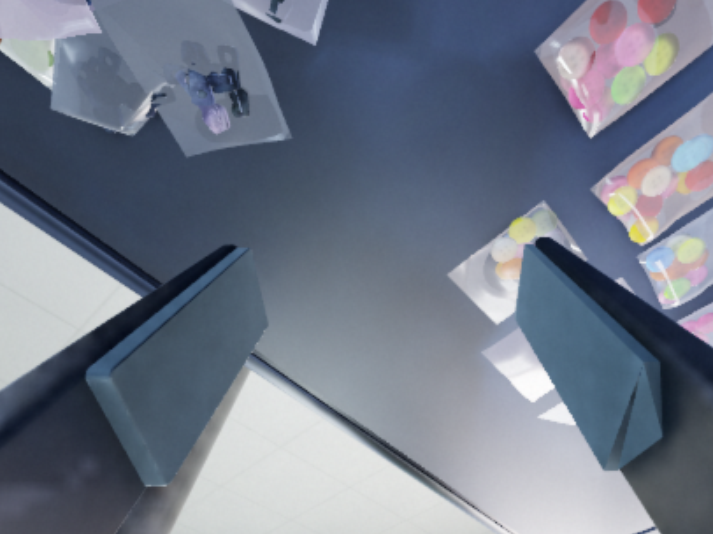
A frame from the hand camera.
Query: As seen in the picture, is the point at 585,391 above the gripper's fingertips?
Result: no
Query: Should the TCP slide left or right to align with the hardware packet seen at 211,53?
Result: left
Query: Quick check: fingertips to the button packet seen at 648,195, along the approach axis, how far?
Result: around 9.2 cm
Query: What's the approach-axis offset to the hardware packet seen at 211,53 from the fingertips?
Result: around 8.6 cm
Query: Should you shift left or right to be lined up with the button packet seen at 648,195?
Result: right
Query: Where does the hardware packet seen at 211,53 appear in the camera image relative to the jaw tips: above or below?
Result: above
